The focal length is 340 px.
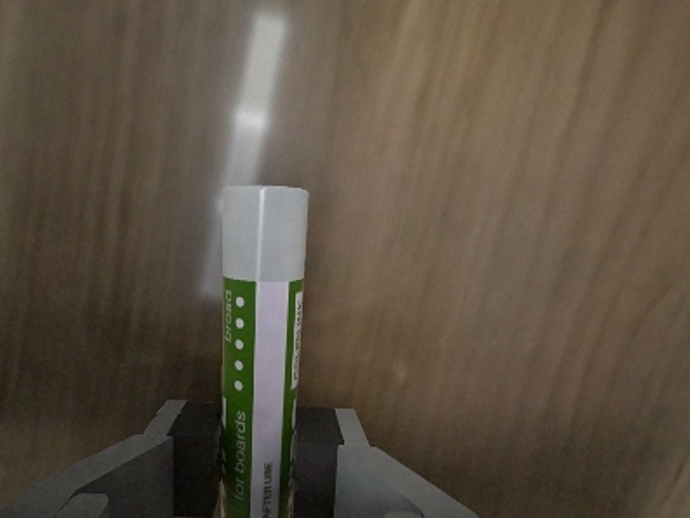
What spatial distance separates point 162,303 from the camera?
0.090m

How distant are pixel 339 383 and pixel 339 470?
0.121 ft

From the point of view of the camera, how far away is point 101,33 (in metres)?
0.082

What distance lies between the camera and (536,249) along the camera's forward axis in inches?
4.36

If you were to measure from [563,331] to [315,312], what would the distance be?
0.072m

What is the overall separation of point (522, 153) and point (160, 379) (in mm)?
121

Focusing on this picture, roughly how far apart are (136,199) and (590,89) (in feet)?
0.414

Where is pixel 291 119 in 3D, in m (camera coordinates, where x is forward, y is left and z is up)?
(0.094, 0.016, 0.038)

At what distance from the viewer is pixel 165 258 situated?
0.089m

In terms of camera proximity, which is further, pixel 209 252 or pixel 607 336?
pixel 607 336

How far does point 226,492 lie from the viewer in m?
0.070

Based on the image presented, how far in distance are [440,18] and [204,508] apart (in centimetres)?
13.0

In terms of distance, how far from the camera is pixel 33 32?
0.078m

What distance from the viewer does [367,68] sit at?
0.319ft

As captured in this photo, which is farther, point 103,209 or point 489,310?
point 489,310

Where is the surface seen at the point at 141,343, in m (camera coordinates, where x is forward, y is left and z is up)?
(0.089, 0.061, -0.025)

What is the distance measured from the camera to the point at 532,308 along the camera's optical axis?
112mm

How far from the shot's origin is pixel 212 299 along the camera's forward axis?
93 mm

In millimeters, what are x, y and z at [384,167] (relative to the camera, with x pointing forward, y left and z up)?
(100, -9, 25)

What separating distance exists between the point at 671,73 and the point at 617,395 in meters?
0.089

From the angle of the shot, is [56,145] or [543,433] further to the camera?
[543,433]
